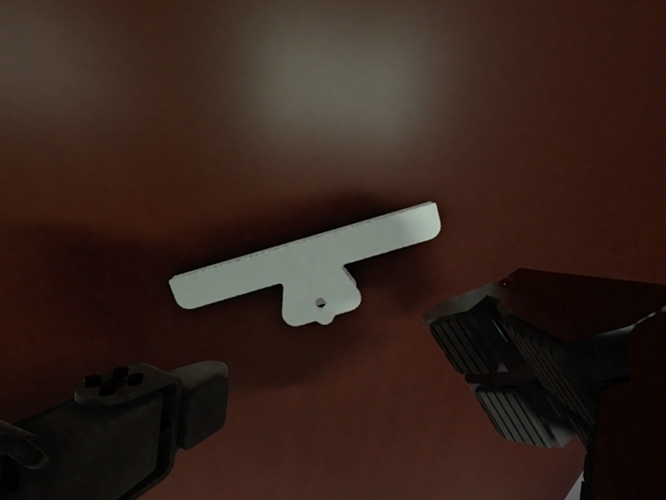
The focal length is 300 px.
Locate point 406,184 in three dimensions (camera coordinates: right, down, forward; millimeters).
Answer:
(40, -35, 161)

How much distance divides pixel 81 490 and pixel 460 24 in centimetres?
20.6

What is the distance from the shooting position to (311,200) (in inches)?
6.23

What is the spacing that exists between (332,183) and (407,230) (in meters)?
0.048

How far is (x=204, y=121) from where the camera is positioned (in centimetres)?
13.7

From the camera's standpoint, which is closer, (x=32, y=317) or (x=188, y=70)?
(x=188, y=70)

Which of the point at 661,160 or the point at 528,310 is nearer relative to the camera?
the point at 528,310

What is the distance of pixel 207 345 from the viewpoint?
0.618 feet

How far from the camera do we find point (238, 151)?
0.144 m

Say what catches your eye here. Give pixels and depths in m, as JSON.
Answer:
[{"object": "white bag clip", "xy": [313, 277], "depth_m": 0.163}]

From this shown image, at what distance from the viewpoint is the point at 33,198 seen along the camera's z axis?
0.142 m

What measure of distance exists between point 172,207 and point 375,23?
0.128 metres

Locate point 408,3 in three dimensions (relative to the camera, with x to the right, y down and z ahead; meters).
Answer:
(0.032, -0.106, 0.128)

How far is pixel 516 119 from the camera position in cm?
15.4

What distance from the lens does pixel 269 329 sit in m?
0.189

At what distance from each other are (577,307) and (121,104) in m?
0.176

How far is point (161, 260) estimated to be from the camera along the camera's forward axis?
16.2 centimetres

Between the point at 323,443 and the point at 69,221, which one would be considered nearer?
the point at 69,221
